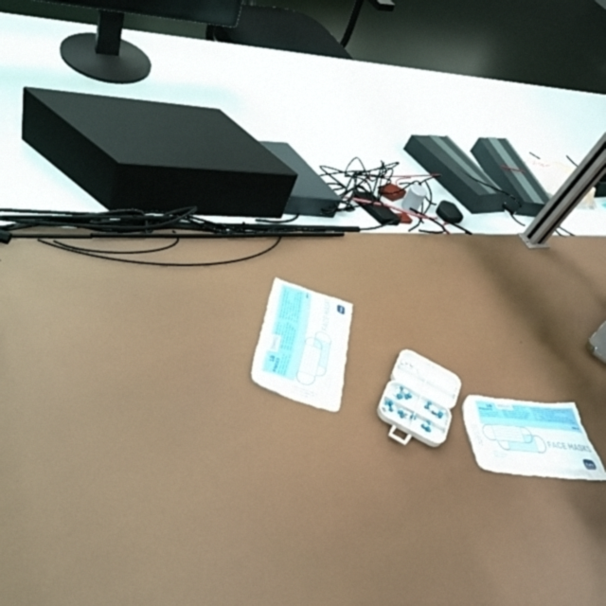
### What's the camera depth reading for the flat white packet at (297, 344)? Use m. Answer in JSON.
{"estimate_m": 1.10}

### Compute the depth of pixel (151, 382) in camera coordinates. Use m. Answer in JSON.
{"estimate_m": 0.98}

### Work out how far pixel (449, 371) is from the camera's viewpoint. Use m. Answer in JSON.
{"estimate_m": 1.16}

### Determine the distance from the open white pill box at (414, 393) to pixel (470, 333). Use m. Answer in JSON.
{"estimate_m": 0.24}

### Along the viewing direction, how far away is the open white pill box at (414, 393)? Use m. Answer in JSON.
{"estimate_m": 1.10}

